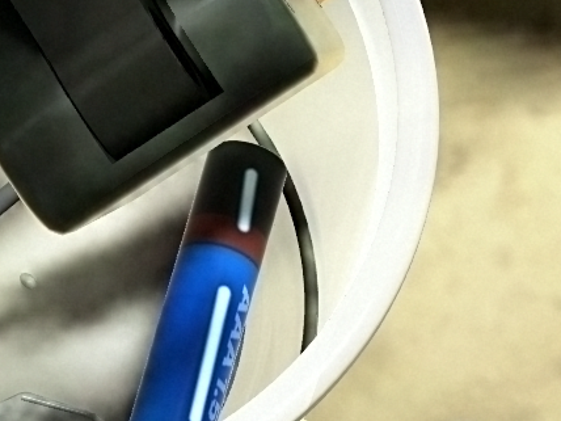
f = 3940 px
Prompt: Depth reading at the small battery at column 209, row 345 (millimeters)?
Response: around 487 millimeters

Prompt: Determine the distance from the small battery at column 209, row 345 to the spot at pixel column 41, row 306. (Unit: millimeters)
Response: around 25 millimeters

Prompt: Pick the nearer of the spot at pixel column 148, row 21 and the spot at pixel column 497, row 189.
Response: the spot at pixel column 148, row 21

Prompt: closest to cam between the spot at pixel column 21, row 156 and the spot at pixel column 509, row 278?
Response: the spot at pixel column 21, row 156

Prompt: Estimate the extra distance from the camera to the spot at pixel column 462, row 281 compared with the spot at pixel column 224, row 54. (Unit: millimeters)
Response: around 184 millimeters

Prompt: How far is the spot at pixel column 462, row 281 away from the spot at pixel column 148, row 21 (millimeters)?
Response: around 188 millimeters

